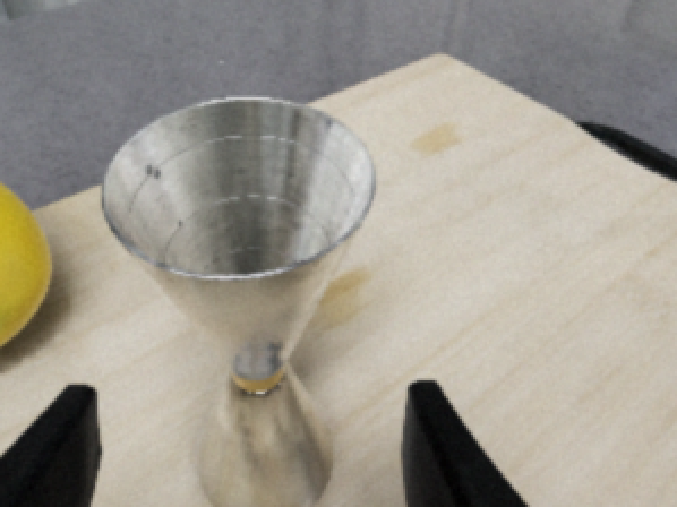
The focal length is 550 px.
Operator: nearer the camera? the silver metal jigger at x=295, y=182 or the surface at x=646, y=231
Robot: the silver metal jigger at x=295, y=182
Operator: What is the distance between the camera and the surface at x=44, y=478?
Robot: approx. 9.2 cm
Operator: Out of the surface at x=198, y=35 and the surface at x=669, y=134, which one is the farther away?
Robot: the surface at x=198, y=35
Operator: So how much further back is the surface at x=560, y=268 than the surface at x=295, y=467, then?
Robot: approx. 7.7 cm
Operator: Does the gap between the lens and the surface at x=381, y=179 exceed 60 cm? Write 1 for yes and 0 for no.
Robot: 0
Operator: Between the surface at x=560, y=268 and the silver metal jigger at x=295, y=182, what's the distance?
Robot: approx. 15.5 cm
